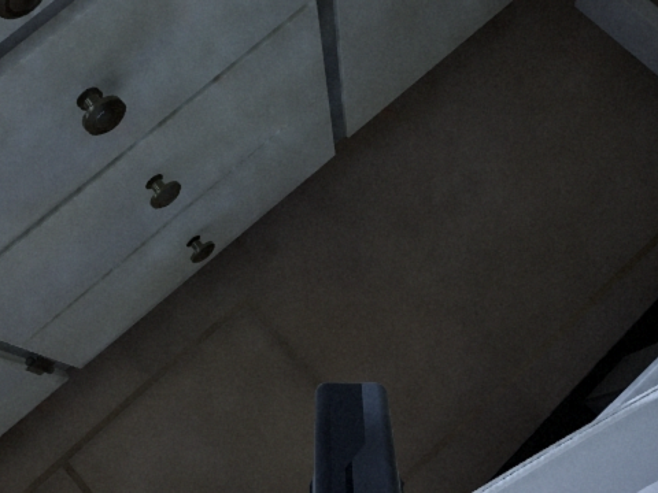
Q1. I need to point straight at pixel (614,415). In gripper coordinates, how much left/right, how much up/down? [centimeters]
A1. right: 11.8 / down: 14.1

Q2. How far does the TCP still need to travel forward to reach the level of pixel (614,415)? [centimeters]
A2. 18.6

